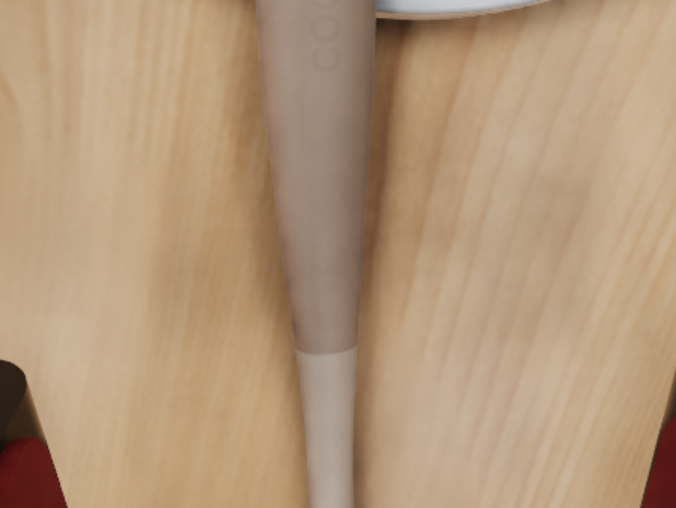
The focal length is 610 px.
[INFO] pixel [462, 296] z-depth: 0.16 m
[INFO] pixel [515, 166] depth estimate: 0.15 m
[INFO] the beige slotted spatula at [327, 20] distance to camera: 0.11 m
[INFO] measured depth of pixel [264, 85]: 0.12 m
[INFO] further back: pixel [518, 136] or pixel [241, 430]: Pixel [241, 430]
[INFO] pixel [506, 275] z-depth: 0.16 m
